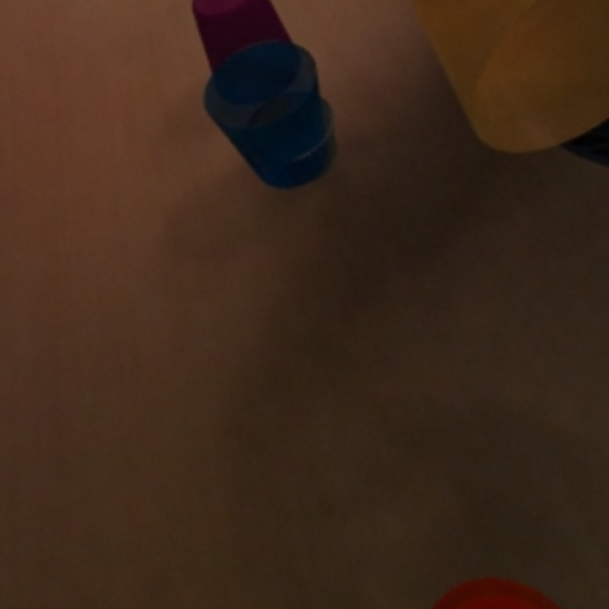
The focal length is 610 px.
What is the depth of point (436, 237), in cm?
39.5
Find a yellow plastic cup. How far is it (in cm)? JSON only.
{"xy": [607, 17], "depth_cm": 23.1}
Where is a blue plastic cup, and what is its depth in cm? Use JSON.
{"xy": [296, 134], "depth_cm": 39.7}
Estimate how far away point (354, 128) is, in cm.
46.5
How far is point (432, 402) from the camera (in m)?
0.342
